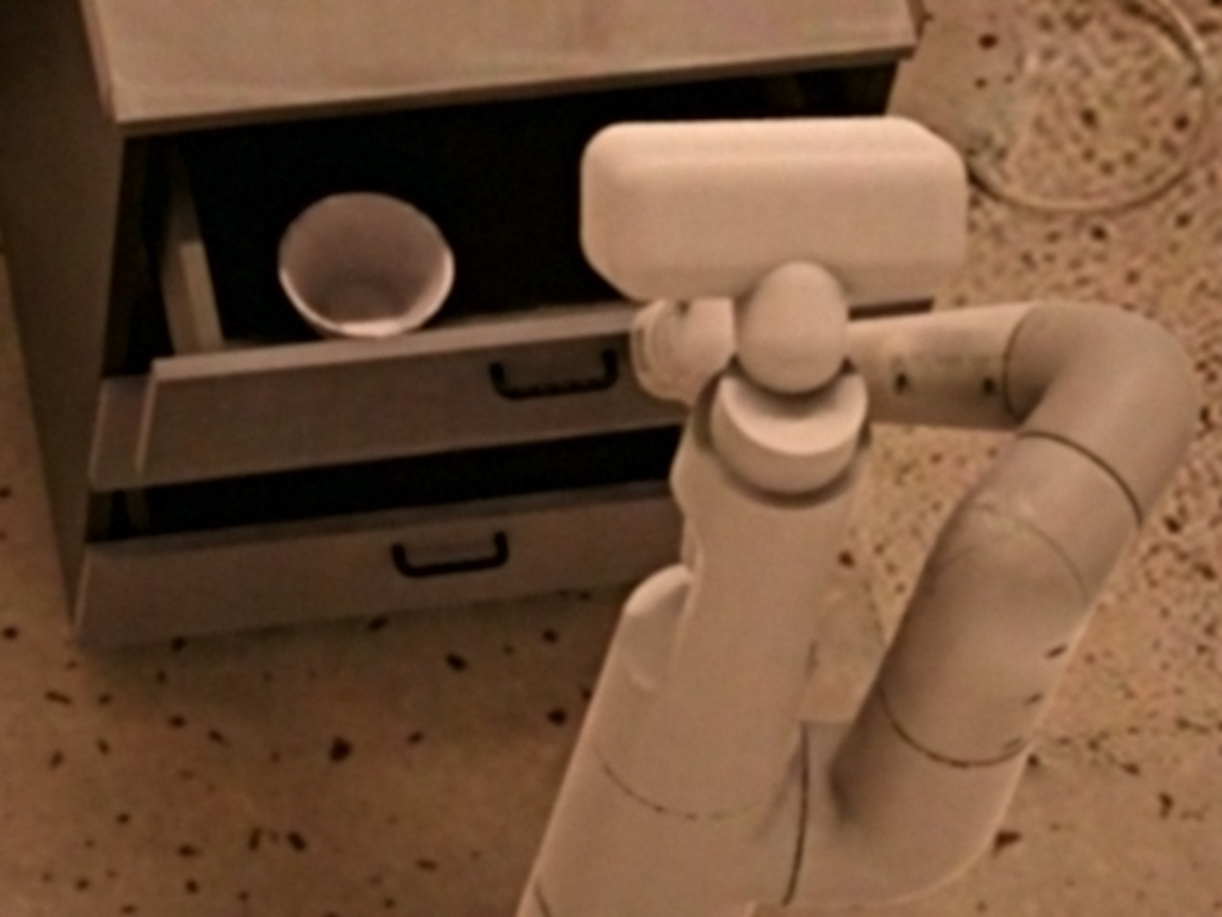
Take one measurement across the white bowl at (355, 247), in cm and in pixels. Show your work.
Real span ≈ 12.9 cm
Opposite edges: (281, 273), (451, 255)
Span in the image = √((451 - 281)² + (273 - 255)²) = 171 px
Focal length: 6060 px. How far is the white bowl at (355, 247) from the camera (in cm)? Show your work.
Distance from the camera = focal length × real span / span in the image = 6060 × 12.9 / 171 = 457.2 cm
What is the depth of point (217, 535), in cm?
486.2
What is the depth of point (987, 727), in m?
3.953
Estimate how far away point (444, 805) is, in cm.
498.6
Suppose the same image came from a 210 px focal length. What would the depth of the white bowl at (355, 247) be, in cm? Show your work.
Distance from the camera = focal length × real span / span in the image = 210 × 12.9 / 171 = 15.8 cm
